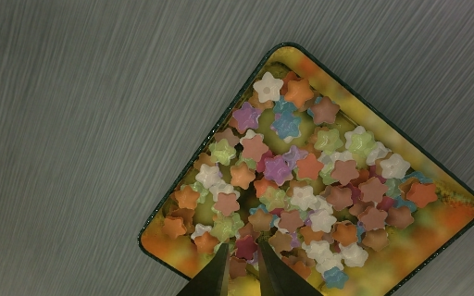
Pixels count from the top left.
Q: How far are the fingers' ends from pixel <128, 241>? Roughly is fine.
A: The Euclidean distance from the gripper fingertips to pixel <128, 241> is 0.11m.
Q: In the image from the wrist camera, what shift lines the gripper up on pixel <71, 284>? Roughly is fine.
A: Getting the TCP in line with pixel <71, 284> takes 0.18m left and 0.05m down.
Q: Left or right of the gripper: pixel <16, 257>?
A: Pixel <16, 257> is positioned to the gripper's left.
